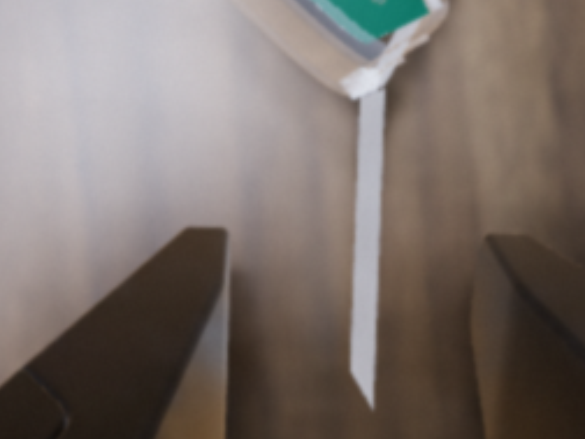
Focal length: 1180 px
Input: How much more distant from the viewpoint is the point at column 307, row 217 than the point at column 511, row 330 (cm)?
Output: 2.9 cm
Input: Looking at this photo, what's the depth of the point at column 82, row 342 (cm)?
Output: 8.1 cm
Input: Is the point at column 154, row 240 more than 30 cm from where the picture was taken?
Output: No
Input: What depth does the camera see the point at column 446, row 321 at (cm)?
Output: 12.7 cm
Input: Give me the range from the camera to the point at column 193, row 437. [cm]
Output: 8.4 cm
